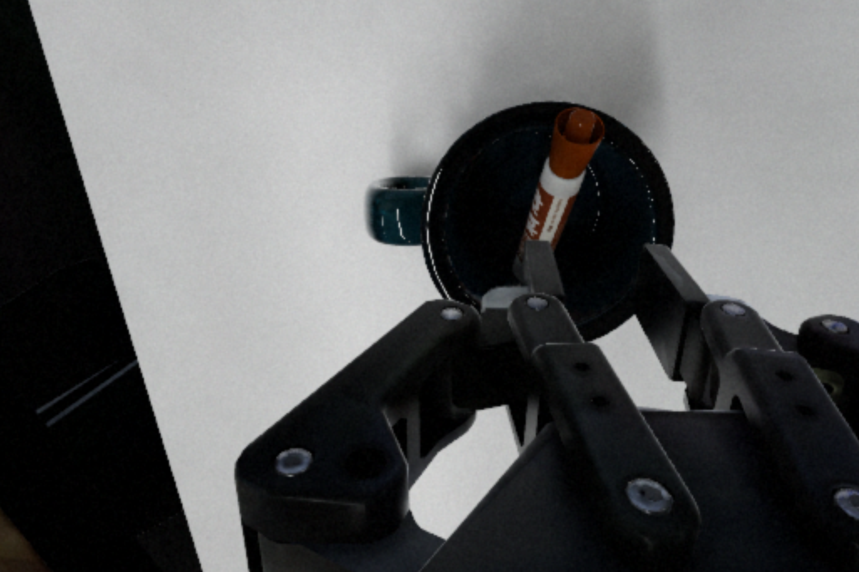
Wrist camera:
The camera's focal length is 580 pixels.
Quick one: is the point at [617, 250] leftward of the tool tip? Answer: nope
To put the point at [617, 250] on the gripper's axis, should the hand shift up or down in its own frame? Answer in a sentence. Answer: In the gripper's own frame, pointing straight at the point at [617, 250] requires the gripper to move down.
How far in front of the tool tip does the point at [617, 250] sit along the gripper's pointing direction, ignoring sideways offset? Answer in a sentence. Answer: The fingertips would draw level with the point at [617, 250] after a forward move of 100 millimeters.
